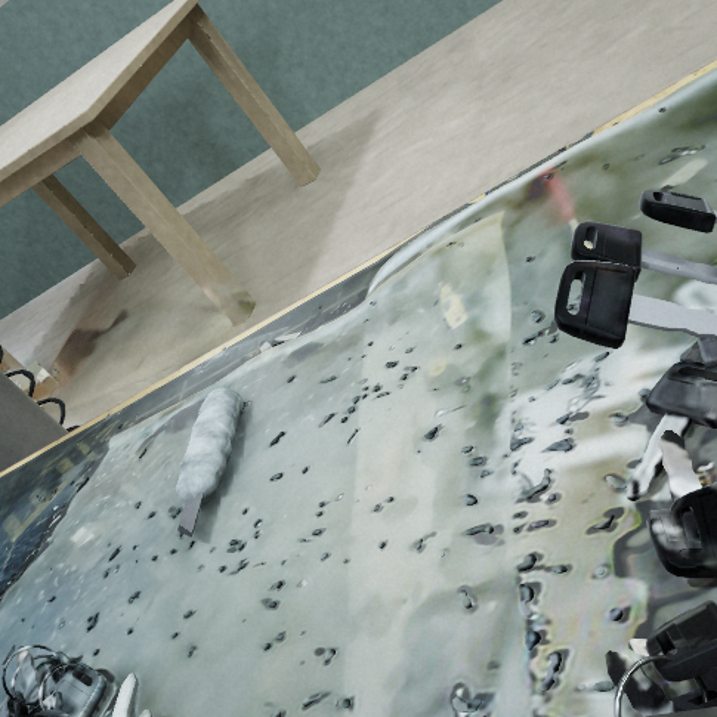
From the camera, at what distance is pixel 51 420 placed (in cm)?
102.9

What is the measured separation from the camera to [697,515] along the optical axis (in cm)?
24.9

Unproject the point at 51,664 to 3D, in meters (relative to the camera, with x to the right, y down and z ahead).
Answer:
(-0.136, 0.135, 0.400)

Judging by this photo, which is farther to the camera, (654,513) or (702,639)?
(654,513)

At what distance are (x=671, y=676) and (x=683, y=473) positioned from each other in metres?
0.072

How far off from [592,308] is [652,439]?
2.27 inches

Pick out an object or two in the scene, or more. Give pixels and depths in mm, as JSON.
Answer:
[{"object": "keys", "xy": [692, 552], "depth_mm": 246}]

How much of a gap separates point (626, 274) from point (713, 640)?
4.18 inches

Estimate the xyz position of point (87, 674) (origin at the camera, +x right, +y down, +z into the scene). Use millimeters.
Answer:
(-113, 132, 379)

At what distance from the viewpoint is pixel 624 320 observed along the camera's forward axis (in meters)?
0.259

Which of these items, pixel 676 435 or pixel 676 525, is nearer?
pixel 676 525

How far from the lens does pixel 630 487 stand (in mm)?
285

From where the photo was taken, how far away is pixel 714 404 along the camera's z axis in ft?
0.936

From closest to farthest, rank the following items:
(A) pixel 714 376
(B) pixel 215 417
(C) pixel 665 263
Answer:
(C) pixel 665 263 < (A) pixel 714 376 < (B) pixel 215 417

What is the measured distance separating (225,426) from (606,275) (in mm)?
242

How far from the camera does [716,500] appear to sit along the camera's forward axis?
24.9 centimetres

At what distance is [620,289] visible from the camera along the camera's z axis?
10.39 inches

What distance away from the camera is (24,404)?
0.998 metres
